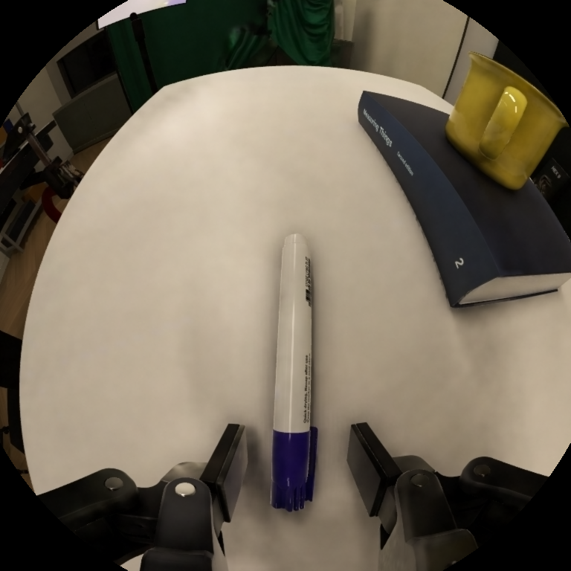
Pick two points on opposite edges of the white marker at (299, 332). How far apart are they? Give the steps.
Actual span ≈ 1.4 cm
Endpoints: (278, 332), (311, 333)
Span in pixels = √((311 - 278)² + (333 - 332)²) = 33 px
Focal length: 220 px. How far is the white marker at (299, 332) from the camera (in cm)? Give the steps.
Depth = focal length · actual span / span in pixels = 220 · 1.4 / 33 = 9.3 cm
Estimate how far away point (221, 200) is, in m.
0.146
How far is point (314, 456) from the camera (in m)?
0.076
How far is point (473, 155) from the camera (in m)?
0.105
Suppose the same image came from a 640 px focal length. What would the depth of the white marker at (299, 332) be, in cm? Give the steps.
Depth = focal length · actual span / span in pixels = 640 · 1.4 / 33 = 27.2 cm
